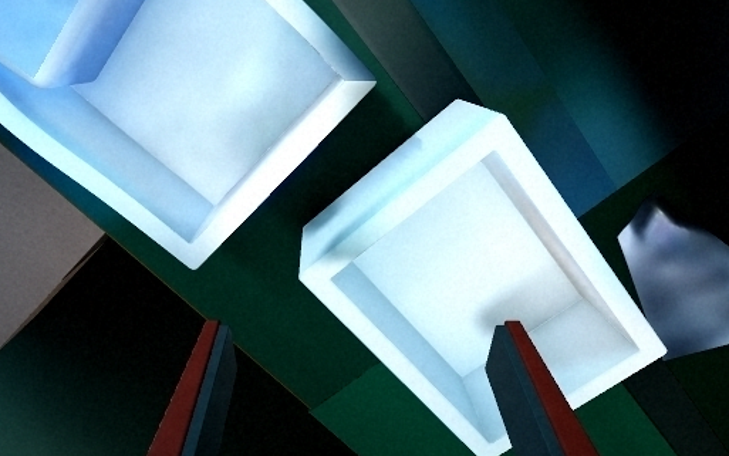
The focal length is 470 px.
Given 99 cm, is the empty white box located at (401, 274) nearer the camera than that? Yes or no? yes
Could you estimate how far point (456, 169) is from the camera in centimetres? 34.0 cm
Find the distance between point (557, 81) and point (184, 164). Use centimetres. 34.2 cm
What's the depth to point (307, 230) in centimetres? 43.8 cm
Find the depth of point (184, 164). Use centimetres. 41.0 cm
Which of these two is further from the camera: point (567, 330), point (365, 19)? point (567, 330)
Tell me the distance between point (365, 19) and point (456, 169). Use centimetres. 16.2 cm
What's nearer the camera in this picture, point (557, 81) or point (178, 54)? point (178, 54)
